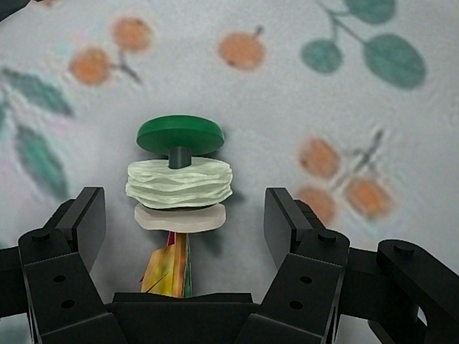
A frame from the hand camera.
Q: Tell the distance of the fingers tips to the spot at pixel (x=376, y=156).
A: approx. 9.9 centimetres
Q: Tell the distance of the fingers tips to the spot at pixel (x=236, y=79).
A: approx. 7.9 centimetres
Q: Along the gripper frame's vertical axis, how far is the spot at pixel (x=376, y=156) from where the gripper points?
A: up: 1.1 centimetres
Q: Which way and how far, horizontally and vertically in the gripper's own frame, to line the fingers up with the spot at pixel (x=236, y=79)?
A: right: 2.6 centimetres, then up: 4.6 centimetres
